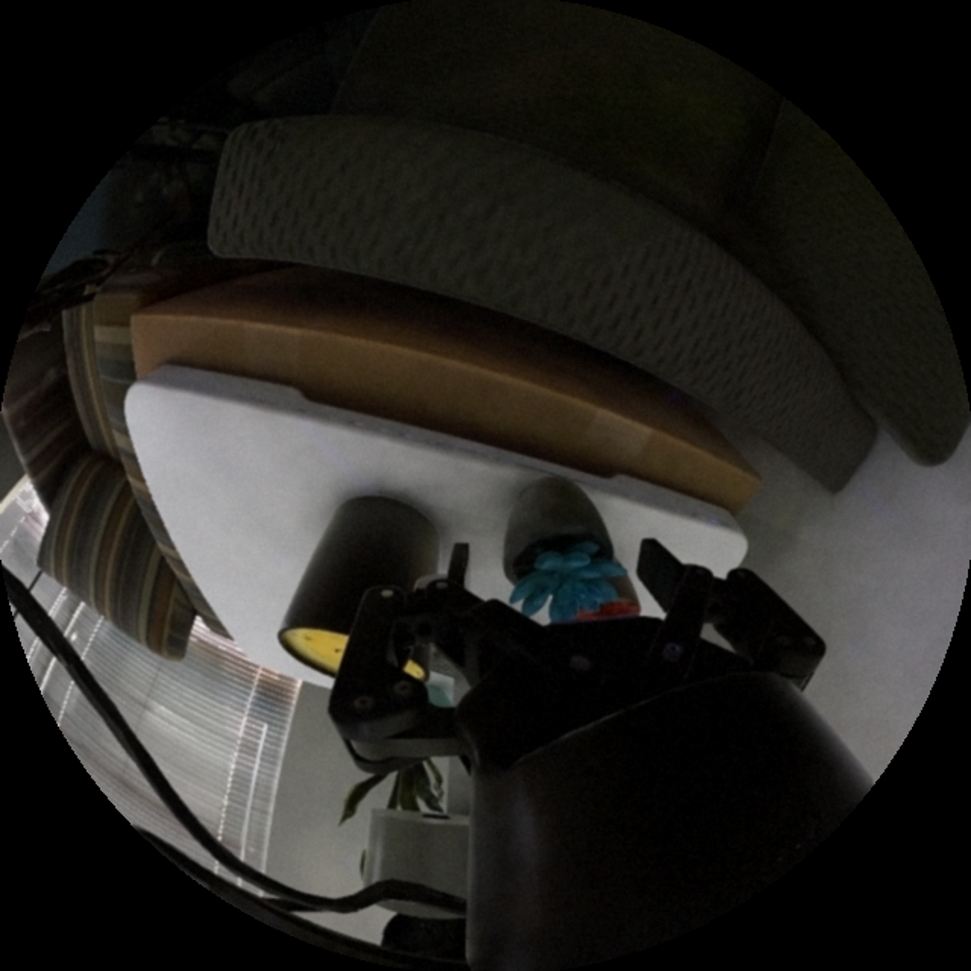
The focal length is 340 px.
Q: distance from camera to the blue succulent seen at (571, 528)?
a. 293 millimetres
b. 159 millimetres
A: b
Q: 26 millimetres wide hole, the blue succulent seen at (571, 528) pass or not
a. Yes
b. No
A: b
